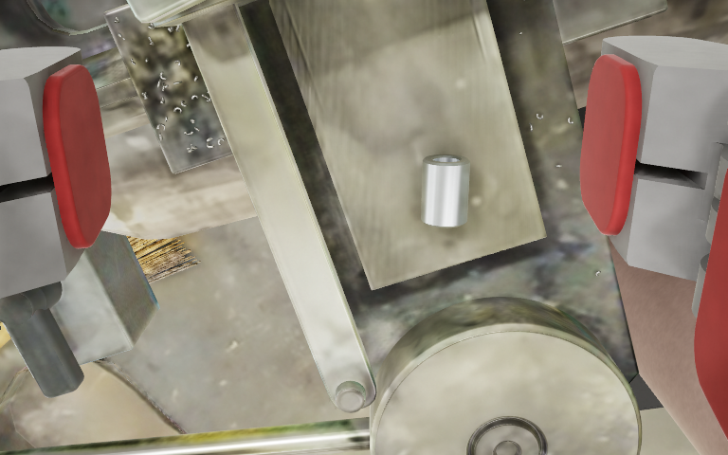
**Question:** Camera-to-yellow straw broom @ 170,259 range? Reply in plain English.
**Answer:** 1.126 meters or so.

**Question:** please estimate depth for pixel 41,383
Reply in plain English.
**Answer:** Approximately 0.449 meters.

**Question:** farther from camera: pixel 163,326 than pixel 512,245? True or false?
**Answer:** True.

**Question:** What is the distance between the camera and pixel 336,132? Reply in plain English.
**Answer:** About 0.217 meters.

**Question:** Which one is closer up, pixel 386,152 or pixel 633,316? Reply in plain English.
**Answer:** Pixel 386,152 is nearer.

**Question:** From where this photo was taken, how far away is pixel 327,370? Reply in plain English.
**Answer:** Pixel 327,370 sits about 0.221 meters away.

